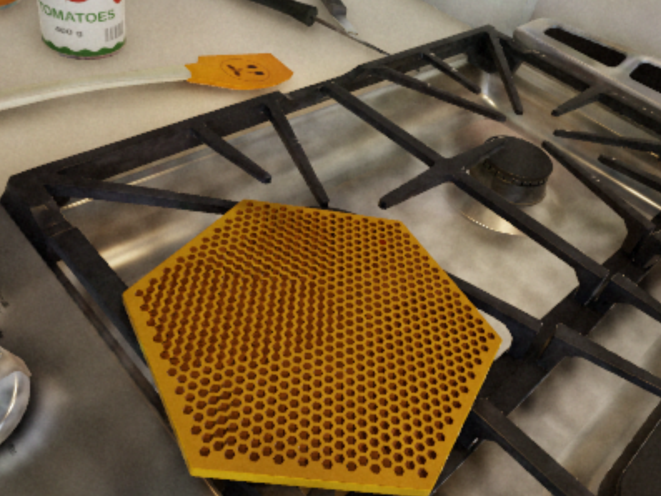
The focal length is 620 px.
point-to-point distance the surface at (x=603, y=297)–the orange trivet at (x=335, y=358):
201 mm
point-to-point distance the tin can at (x=89, y=29)–the surface at (x=583, y=138):
443 mm
point-to-point distance the surface at (x=473, y=338)–the surface at (x=561, y=418):
124 mm
point-to-point distance the surface at (x=248, y=213)–the surface at (x=59, y=428):
150 mm
